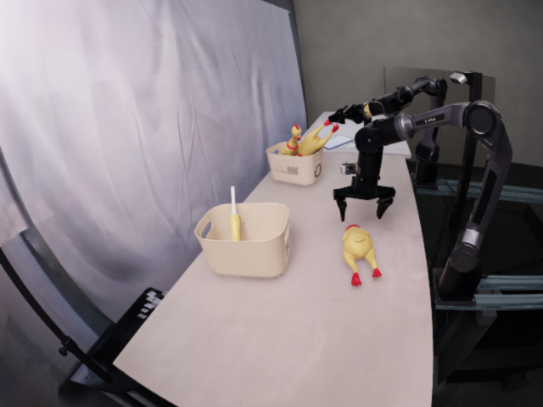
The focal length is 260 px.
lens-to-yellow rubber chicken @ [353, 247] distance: 67.8 cm
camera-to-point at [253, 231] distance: 81.5 cm
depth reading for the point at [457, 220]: 72.8 cm
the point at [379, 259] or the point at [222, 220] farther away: The point at [222, 220]
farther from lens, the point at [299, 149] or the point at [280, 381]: The point at [299, 149]
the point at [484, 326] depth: 48.9 cm
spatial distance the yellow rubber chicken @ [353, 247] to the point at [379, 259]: 9.8 cm
